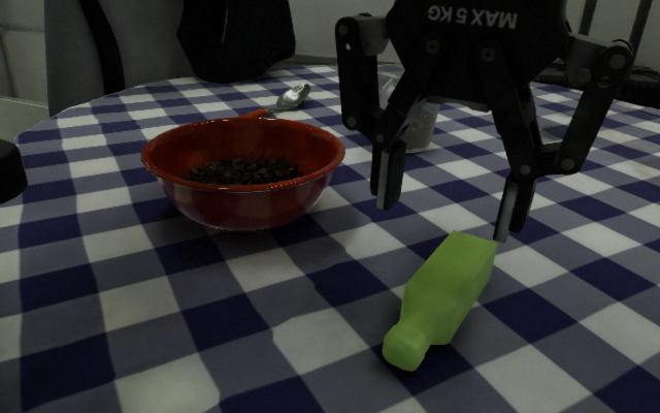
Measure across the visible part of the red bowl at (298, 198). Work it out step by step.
Physical span: about 12.9 cm
Edge pixels: (152, 174), (331, 174)
Span in the image = 331 - 152 = 179 px
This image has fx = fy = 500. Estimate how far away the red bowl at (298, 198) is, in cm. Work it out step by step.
Distance = focal length * physical span / span in the image = 500 * 12.9 / 179 = 36.0 cm
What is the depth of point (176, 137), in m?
0.439
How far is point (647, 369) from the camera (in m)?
0.278
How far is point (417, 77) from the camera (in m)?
0.242
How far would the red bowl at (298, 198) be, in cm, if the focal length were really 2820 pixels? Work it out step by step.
Distance = focal length * physical span / span in the image = 2820 * 12.9 / 179 = 203.2 cm
